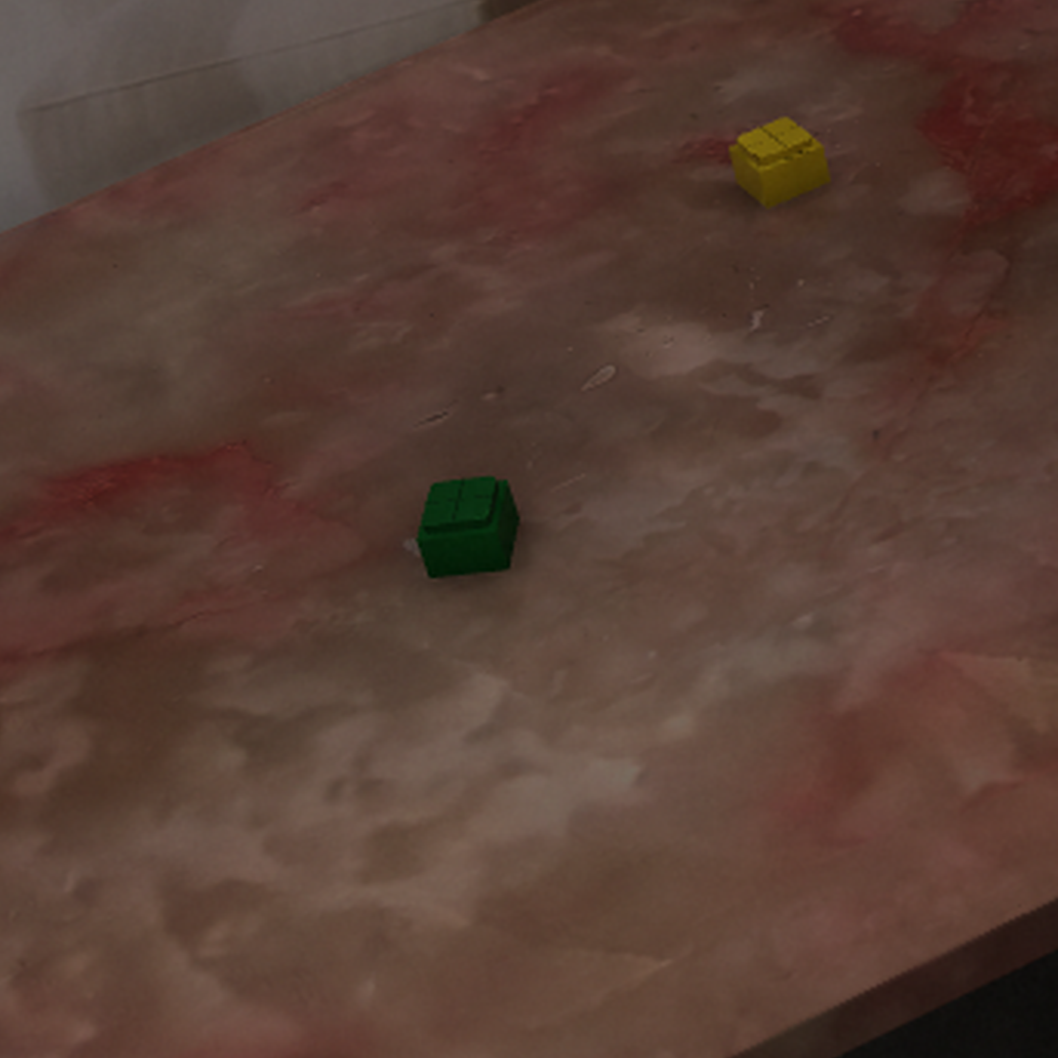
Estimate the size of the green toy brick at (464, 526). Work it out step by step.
Physical span ~ 4.1 cm
Edge pixels: (418, 531), (519, 521)
Apparent span = sqrt((519 - 418)**2 + (531 - 521)**2) = 101 px
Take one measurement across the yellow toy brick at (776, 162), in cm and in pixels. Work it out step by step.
Physical span ~ 4.4 cm
Edge pixels: (735, 180), (820, 143)
Apparent span = sqrt((820 - 735)**2 + (180 - 143)**2) = 93 px
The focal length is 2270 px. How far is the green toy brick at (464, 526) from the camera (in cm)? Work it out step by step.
Depth = focal length * physical span / apparent span = 2270 * 4.1 / 101 = 92.1 cm
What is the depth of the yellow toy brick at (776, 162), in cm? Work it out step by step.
Depth = focal length * physical span / apparent span = 2270 * 4.4 / 93 = 107.4 cm
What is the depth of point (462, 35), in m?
1.274
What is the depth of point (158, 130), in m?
1.268
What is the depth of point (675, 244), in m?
1.016
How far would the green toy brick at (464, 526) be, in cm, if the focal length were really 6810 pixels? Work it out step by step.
Depth = focal length * physical span / apparent span = 6810 * 4.1 / 101 = 276.4 cm
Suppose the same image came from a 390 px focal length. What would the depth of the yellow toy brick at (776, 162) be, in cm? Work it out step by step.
Depth = focal length * physical span / apparent span = 390 * 4.4 / 93 = 18.5 cm
